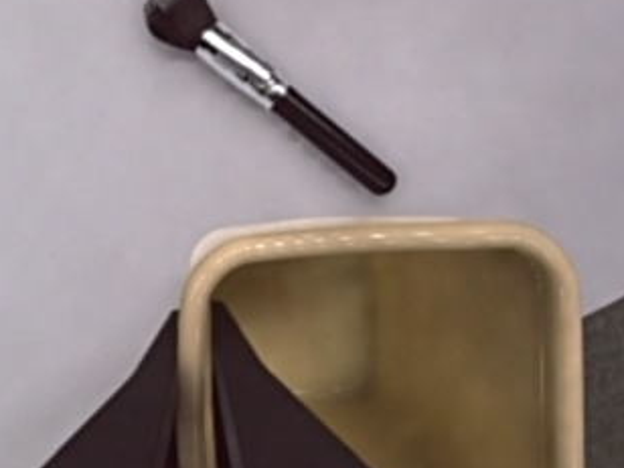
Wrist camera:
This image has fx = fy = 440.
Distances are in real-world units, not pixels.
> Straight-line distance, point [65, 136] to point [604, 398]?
115.3 cm
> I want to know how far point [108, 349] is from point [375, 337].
13.7 cm
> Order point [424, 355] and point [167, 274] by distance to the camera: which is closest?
point [424, 355]
